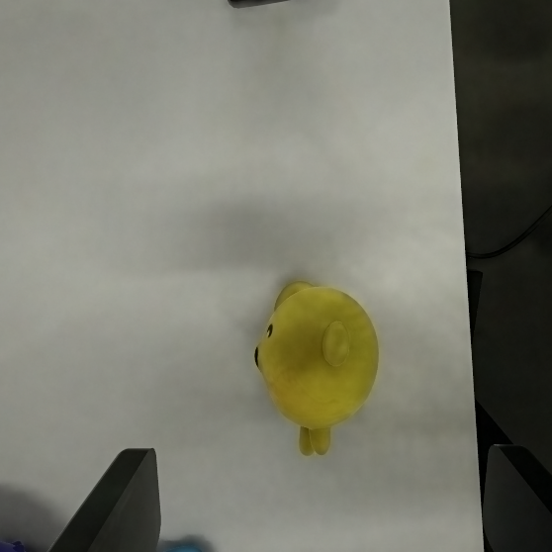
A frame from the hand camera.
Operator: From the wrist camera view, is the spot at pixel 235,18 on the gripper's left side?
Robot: Yes.
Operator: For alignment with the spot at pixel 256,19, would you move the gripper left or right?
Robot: left
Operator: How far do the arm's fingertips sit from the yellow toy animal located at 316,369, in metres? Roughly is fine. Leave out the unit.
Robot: 0.03
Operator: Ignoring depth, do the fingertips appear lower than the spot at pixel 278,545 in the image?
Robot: No.
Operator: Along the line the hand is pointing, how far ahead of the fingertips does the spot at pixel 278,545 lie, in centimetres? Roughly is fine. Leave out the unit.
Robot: 10
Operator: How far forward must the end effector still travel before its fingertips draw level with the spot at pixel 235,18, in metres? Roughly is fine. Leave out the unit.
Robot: 0.10
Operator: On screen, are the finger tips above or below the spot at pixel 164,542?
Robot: Above.
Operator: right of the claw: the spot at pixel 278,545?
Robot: No.
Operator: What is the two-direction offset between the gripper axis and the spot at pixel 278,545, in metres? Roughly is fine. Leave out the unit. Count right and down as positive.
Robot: -0.02, 0.13
